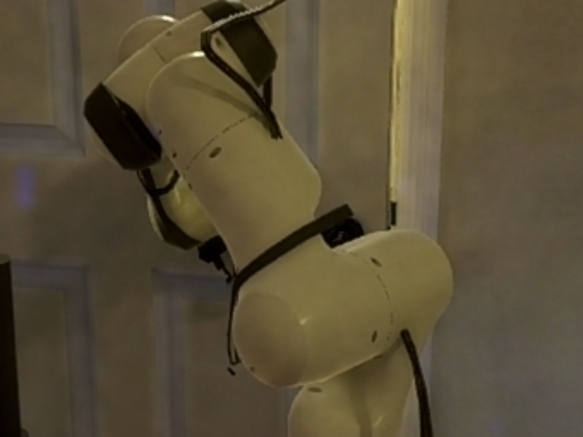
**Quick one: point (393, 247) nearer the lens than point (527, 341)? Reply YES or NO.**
YES

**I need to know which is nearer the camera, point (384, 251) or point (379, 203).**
point (384, 251)

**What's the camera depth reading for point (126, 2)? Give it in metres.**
2.20

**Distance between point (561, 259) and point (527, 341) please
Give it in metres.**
0.14

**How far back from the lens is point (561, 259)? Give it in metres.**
2.34

